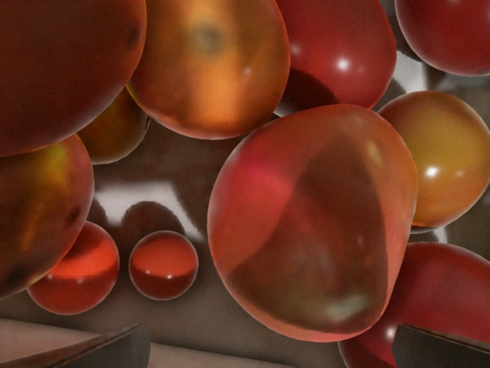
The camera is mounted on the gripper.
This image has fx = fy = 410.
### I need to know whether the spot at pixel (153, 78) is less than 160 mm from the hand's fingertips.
yes

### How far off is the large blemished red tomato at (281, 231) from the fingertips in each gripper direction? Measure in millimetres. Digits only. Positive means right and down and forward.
(3, -27, 15)

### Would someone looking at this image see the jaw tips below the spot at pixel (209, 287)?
yes

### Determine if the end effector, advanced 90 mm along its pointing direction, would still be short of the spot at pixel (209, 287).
no

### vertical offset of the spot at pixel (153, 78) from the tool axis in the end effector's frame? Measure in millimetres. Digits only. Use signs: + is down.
-64

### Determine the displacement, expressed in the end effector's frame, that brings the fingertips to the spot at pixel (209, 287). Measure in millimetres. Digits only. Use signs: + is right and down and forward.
(-25, 43, 64)

